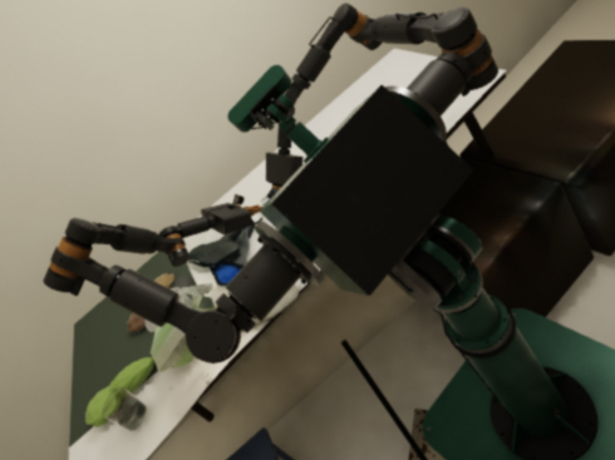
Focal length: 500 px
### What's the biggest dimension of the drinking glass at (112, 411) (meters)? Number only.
0.12

